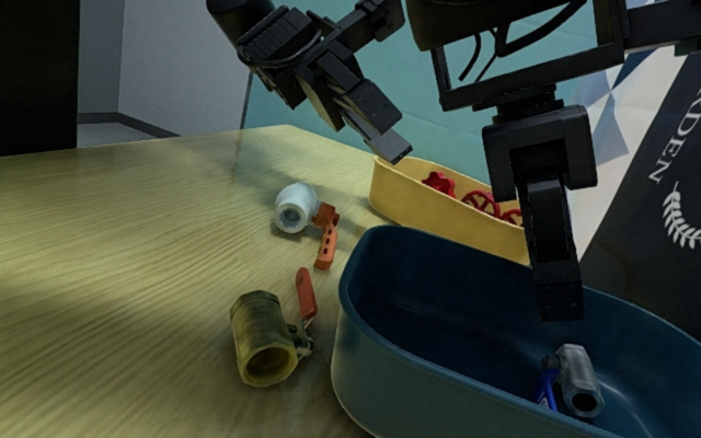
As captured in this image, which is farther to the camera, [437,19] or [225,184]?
[225,184]

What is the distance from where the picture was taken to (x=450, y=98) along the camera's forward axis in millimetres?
240

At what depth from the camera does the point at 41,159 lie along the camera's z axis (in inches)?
15.47

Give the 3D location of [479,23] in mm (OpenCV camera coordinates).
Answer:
(61, -93, 185)

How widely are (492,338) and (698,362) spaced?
0.422 feet

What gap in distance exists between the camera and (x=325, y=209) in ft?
1.313

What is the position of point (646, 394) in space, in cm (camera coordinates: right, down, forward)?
(21.3, 12.6, 27.9)

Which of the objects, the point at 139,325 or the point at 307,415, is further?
the point at 139,325

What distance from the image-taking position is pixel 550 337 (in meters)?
0.310

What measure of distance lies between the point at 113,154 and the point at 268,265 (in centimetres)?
27.2

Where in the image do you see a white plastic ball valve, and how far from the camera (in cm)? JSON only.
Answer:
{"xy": [300, 211], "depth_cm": 37.2}

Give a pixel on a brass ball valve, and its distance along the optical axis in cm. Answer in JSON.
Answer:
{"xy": [280, 345], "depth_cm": 20.2}

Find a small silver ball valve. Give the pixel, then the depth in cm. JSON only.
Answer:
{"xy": [579, 387], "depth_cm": 25.3}

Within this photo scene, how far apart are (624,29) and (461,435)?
21.9cm

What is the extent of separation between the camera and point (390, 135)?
0.404 m

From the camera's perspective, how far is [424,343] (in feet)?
0.938

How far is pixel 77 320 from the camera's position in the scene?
8.59 inches

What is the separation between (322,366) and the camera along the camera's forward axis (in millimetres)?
239

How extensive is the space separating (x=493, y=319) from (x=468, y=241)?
13.7 cm

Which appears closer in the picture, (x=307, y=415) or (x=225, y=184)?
(x=307, y=415)
